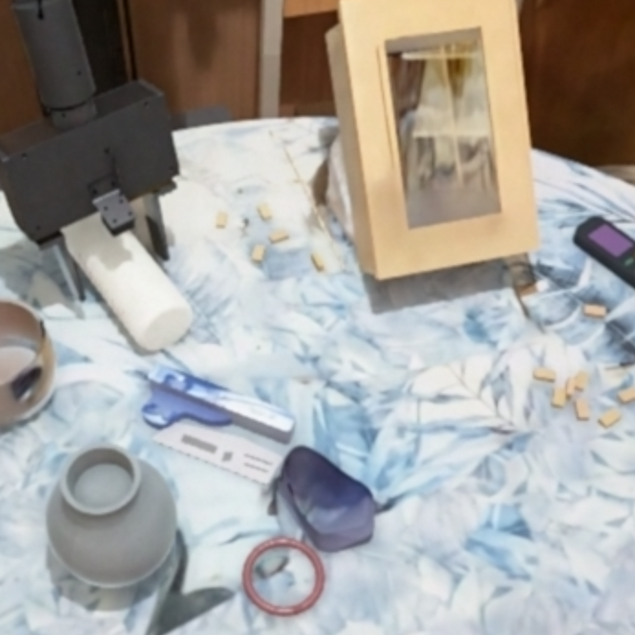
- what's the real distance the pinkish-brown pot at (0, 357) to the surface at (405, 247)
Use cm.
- Around 39.7 cm, point to point.
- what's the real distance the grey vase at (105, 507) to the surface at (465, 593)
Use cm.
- Around 30.5 cm, point to point.
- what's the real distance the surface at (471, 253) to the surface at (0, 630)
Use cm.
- Around 53.6 cm, point to point.
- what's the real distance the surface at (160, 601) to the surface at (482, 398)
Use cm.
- Around 35.1 cm, point to point.
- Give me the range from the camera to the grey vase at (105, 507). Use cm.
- The camera is 64.4 cm from the grey vase at (105, 507).
